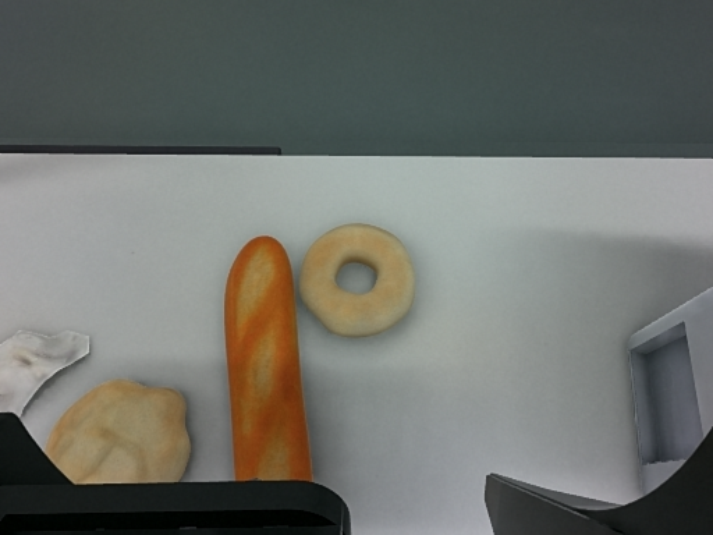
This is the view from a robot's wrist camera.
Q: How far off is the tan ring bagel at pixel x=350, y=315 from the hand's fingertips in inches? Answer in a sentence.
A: Measured at the fingertips, my distance to the tan ring bagel is 9.2 in.
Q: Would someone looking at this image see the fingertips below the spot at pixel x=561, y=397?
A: Yes.
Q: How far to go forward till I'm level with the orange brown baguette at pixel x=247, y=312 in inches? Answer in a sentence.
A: Ignoring sideways offset, the orange brown baguette is ahead of the fingertips along the tool axis by 8.5 in.
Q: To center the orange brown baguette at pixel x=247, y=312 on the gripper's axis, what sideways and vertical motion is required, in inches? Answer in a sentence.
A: Aligning the claw with the orange brown baguette at pixel x=247, y=312 in the tool frame takes 3.9 in to the left and 2.2 in down.
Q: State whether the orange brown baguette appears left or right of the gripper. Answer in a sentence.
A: To bring the tool in line with the orange brown baguette, nudge it left.
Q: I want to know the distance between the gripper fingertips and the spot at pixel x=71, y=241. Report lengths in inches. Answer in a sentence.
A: The separation between the fingertips and the spot at pixel x=71, y=241 measures 16.5 in.
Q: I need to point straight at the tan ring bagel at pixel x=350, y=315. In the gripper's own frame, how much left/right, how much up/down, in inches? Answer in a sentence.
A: The sideways and vertical offset from the gripper's axis to the tan ring bagel at pixel x=350, y=315 is 0.5 in to the left and 2.5 in down.
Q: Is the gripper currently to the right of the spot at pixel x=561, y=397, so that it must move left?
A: No.
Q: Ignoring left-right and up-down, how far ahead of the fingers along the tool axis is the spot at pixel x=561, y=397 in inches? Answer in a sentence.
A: Looking down the gripper's axis, the fingertips are behind the spot at pixel x=561, y=397 by 7.8 in.
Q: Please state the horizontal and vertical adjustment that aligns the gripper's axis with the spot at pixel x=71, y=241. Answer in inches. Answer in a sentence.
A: Aligning the claw with the spot at pixel x=71, y=241 in the gripper's frame takes 11.4 in to the left and 1.1 in down.
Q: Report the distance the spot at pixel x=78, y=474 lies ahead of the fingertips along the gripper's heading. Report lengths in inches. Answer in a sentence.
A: Looking down the gripper's axis, the fingertips are behind the spot at pixel x=78, y=474 by 4.7 in.
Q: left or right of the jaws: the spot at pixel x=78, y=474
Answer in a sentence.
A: Relative to my fingers, the spot at pixel x=78, y=474 is on my left.
